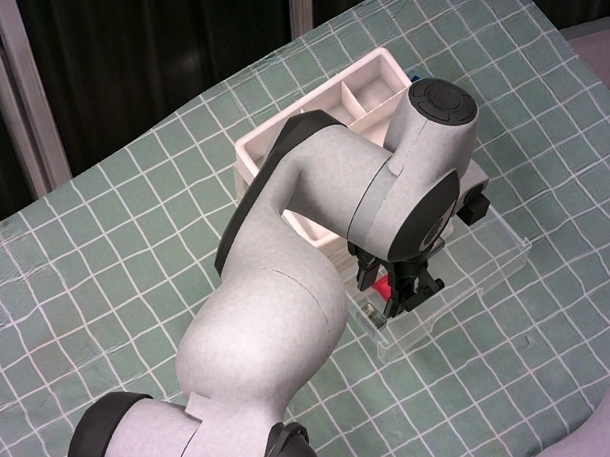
Weighing the surface at x=375, y=144 against the surface at x=42, y=150 for camera distance, the nearer is the surface at x=375, y=144.
The actual distance between the surface at x=410, y=115 and the surface at x=143, y=105 is close to 121 cm.
The actual distance between the surface at x=375, y=144 and the surface at x=42, y=150 is close to 117 cm.
The z-distance from the camera to the surface at x=73, y=142 is 288 cm.
